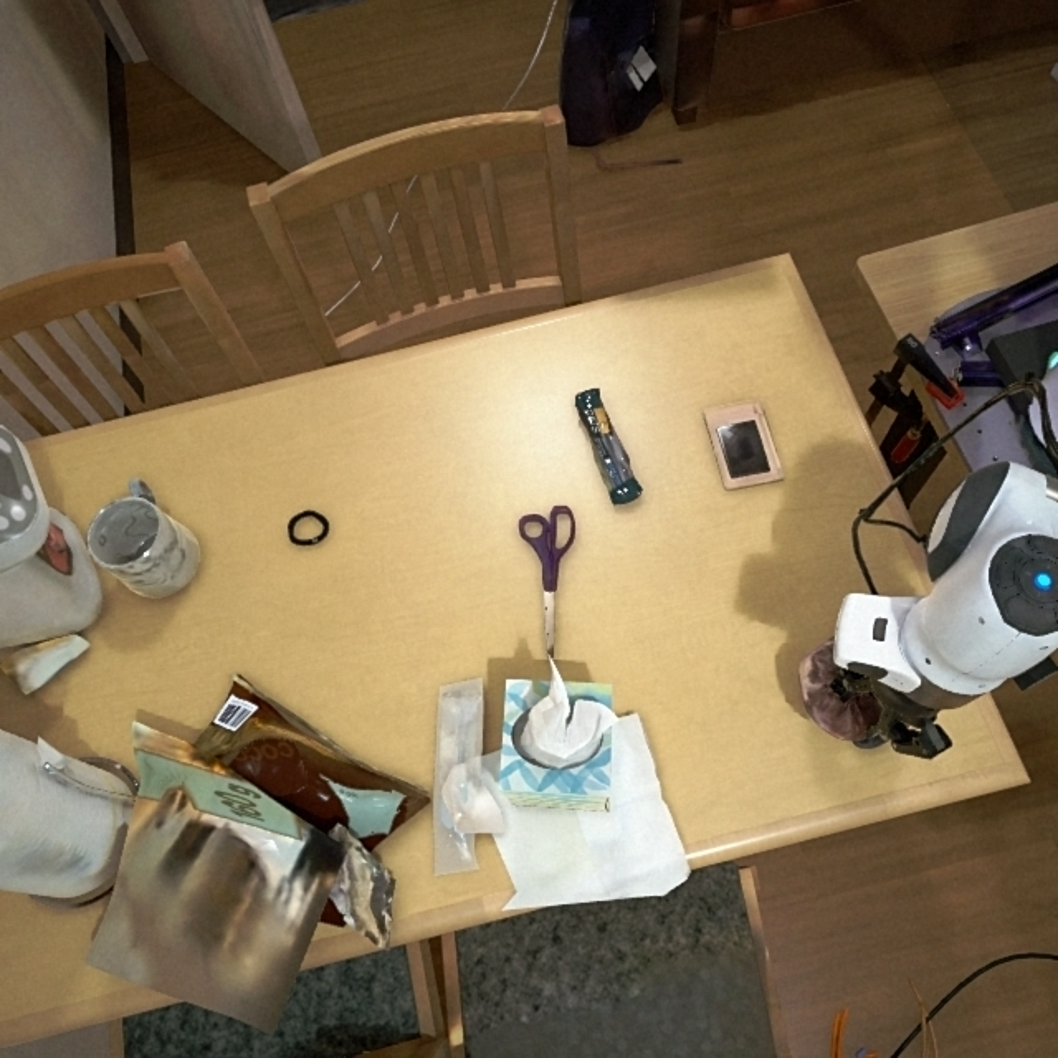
### Quick check: the flat rectangular slab at x=757, y=467 wider than 10 centimetres? Return JSON.
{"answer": false}

### Need the farther of the snack bag at x=217, y=855 and the chair at x=85, y=283 from the camera. Return JSON.
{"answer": "chair"}

### Which is closer: the flat rectangular slab at x=757, y=467, the white paper napkin at x=630, y=835? Return JSON.
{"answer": "white paper napkin"}

